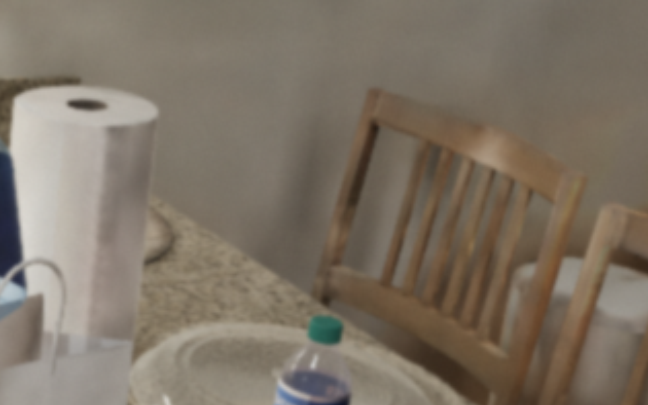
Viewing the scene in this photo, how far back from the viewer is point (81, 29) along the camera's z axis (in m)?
2.554

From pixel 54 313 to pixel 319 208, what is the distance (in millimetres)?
1234

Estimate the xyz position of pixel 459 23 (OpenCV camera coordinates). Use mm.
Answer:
(231, -306, 3003)

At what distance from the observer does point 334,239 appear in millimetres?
2884

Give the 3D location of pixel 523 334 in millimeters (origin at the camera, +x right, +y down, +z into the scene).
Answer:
(289, 191, 2583)

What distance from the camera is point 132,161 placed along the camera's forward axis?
173.3 centimetres

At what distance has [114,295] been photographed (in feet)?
5.814

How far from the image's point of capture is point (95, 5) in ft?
8.380

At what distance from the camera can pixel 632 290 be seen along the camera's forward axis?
9.379 ft

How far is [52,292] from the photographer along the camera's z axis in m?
1.750

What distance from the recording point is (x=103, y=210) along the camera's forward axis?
5.681 ft

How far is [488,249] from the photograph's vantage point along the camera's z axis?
8.852 feet

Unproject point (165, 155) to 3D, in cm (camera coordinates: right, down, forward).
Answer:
(-24.9, -7.4, 272.5)
